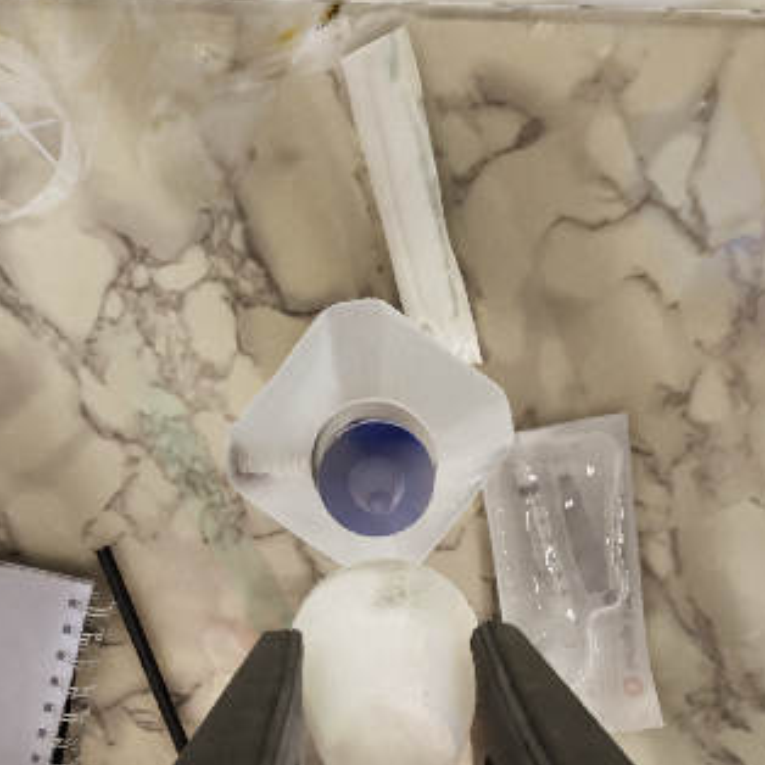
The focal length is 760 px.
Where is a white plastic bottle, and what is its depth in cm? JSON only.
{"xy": [369, 376], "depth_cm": 17.1}
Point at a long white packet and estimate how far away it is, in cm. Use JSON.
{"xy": [405, 159], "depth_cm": 32.7}
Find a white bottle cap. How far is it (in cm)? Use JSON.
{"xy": [371, 678], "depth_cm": 8.0}
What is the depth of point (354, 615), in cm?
9.1
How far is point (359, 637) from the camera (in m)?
0.086
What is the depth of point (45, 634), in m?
0.345
